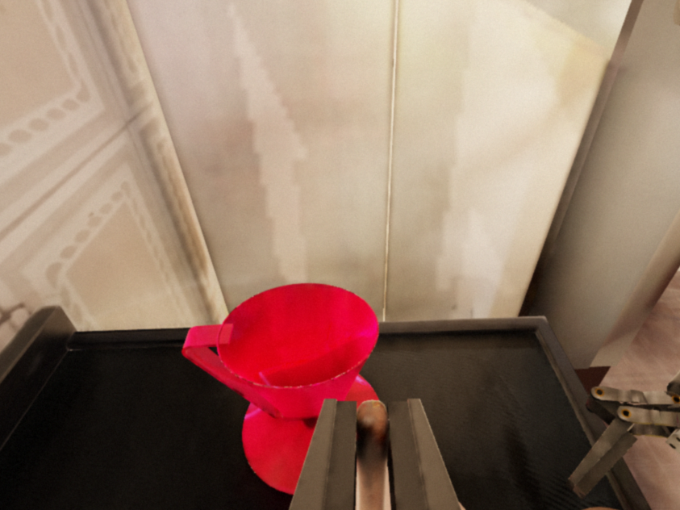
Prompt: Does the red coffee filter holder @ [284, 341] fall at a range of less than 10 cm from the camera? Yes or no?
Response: no

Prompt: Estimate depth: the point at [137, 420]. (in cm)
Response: around 38.4 cm

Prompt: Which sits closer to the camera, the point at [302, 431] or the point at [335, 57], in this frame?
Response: the point at [302, 431]

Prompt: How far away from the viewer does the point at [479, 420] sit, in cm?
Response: around 36.2 cm

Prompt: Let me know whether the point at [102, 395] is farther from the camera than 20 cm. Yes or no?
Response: yes

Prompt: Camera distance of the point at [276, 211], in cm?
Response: around 76.3 cm

